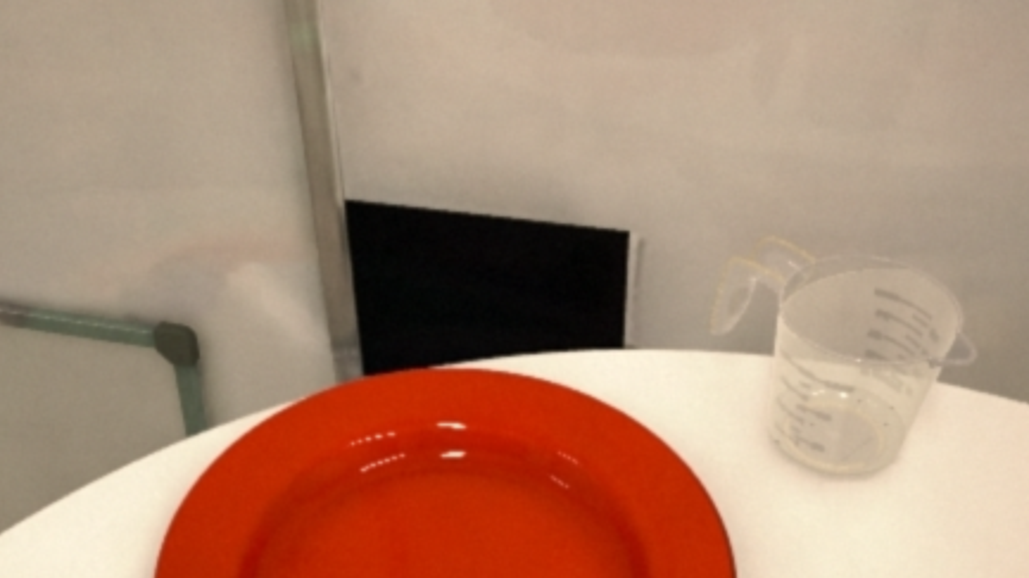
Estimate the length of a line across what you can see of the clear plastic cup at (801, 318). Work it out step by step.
Real span ≈ 11.6 cm
Opposite edges: (729, 261), (919, 413)
Apparent span = √((919 − 729)² + (413 − 261)²) = 243 px
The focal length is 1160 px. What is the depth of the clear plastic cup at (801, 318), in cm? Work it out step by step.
Depth = focal length × real span / apparent span = 1160 × 11.6 / 243 = 55.4 cm
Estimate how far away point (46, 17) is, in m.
0.776
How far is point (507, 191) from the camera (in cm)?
75.5
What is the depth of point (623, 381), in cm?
64.4
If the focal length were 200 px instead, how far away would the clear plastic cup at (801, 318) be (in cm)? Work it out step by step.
Depth = focal length × real span / apparent span = 200 × 11.6 / 243 = 9.5 cm
